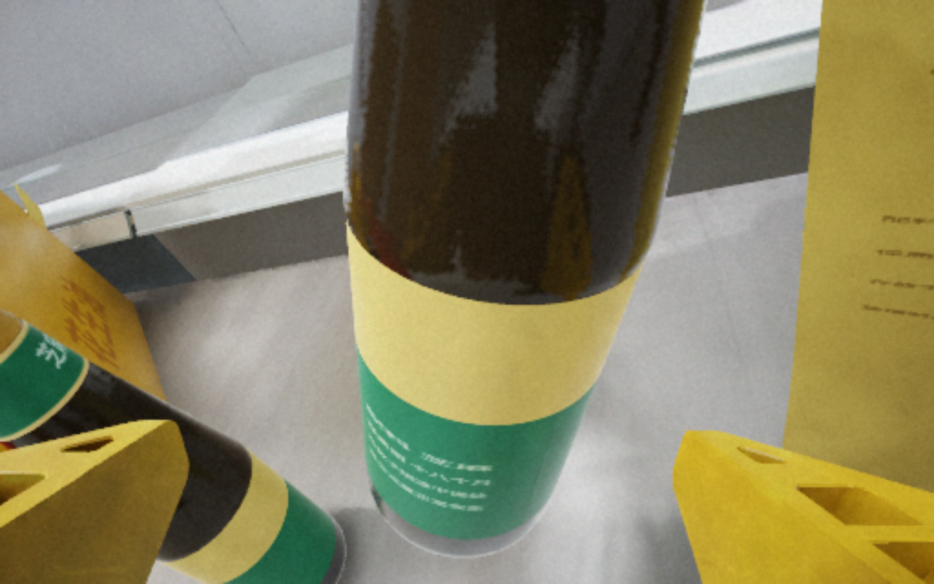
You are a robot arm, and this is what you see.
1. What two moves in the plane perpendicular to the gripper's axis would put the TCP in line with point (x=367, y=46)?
Left: 0.7cm / up: 6.7cm.
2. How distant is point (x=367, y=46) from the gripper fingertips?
6.8cm.
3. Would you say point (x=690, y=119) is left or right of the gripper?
Right.
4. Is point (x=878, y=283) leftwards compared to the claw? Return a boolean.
False
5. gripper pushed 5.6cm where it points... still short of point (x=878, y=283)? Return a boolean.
True
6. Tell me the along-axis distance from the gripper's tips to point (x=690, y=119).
35.1cm.
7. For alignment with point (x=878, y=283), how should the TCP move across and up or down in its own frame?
Right: 14.9cm / down: 1.0cm.
